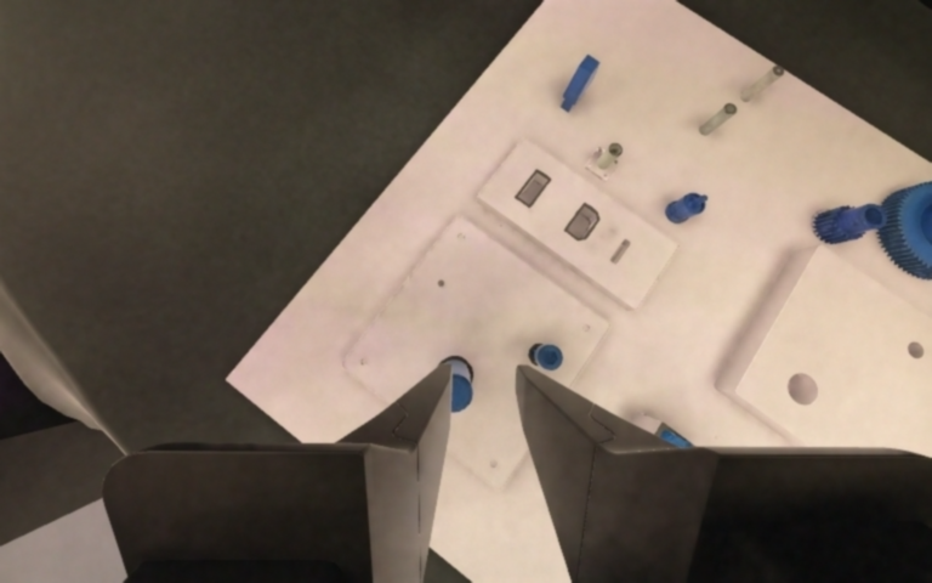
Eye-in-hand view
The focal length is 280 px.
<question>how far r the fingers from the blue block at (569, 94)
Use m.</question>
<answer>0.181 m</answer>
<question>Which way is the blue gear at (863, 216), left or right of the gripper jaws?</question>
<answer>right</answer>
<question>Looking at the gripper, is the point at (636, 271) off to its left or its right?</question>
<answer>right</answer>
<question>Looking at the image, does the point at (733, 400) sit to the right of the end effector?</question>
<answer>yep</answer>
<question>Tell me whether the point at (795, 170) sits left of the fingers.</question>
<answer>nope</answer>
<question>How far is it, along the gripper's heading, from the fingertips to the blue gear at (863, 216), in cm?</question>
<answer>7.0 cm</answer>
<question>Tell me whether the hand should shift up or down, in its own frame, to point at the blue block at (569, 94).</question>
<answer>up</answer>
